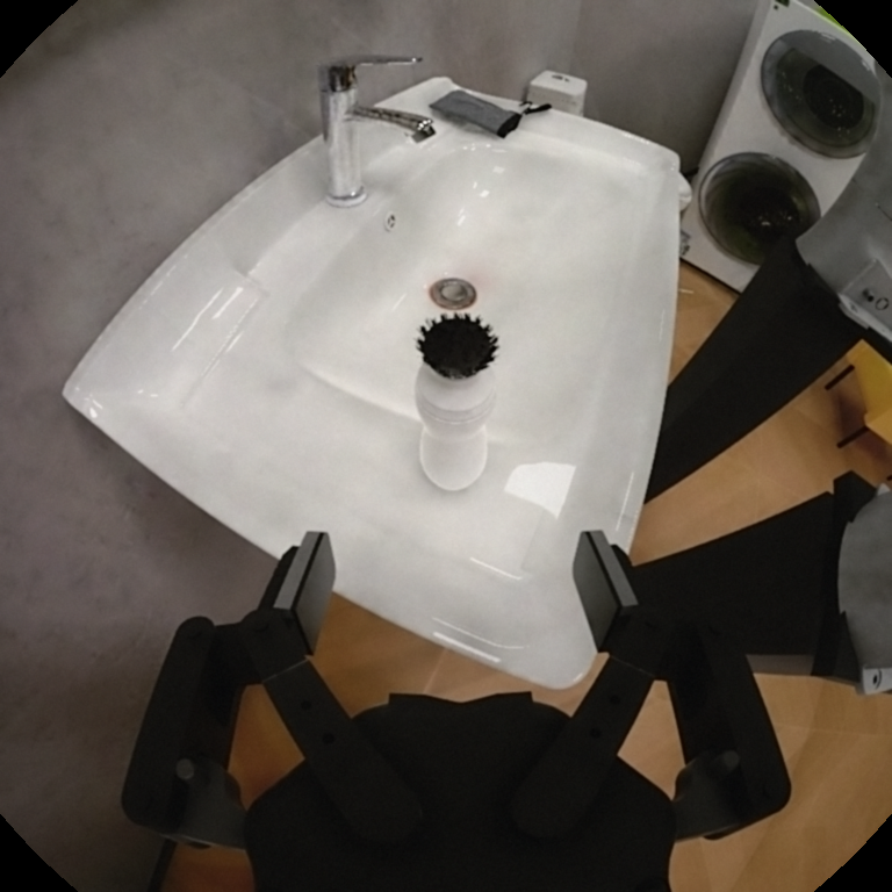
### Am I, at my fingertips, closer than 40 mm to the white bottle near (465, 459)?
nope

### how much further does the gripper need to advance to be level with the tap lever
roughly 294 mm

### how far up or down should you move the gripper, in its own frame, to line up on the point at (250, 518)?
down 54 mm

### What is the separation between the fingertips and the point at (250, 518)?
roughly 162 mm

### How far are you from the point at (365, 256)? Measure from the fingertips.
roughly 413 mm

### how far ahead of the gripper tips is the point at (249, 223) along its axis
roughly 316 mm

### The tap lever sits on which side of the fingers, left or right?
left

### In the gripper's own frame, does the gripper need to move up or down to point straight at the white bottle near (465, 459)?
down

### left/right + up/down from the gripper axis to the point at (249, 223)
left 219 mm / up 154 mm

